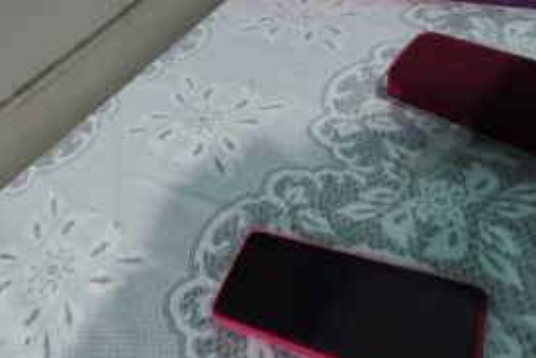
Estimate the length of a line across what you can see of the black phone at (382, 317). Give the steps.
Actual size ~ 17.0 cm
Edge pixels: (234, 259), (482, 356)
Apparent size = sqrt((482 - 234)**2 + (356 - 259)**2) = 266 px
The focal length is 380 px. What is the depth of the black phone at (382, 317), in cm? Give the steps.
Distance = focal length * actual size / apparent size = 380 * 17.0 / 266 = 24.3 cm
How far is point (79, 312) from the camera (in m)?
0.311
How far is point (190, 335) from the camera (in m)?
0.279
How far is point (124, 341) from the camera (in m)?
0.287
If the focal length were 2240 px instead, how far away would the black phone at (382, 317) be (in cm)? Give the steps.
Distance = focal length * actual size / apparent size = 2240 * 17.0 / 266 = 143.2 cm
